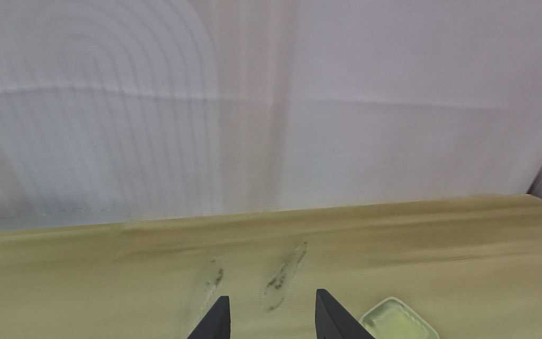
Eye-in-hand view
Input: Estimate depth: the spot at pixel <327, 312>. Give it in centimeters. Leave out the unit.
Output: 8.8
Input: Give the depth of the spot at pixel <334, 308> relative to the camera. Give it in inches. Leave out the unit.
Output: 3.5
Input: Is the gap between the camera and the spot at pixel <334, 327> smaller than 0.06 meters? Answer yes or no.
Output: No.
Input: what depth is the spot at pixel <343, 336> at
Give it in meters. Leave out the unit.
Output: 0.074
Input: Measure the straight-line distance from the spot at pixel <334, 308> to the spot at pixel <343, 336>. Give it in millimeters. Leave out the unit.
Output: 15
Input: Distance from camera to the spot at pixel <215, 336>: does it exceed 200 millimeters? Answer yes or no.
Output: No.
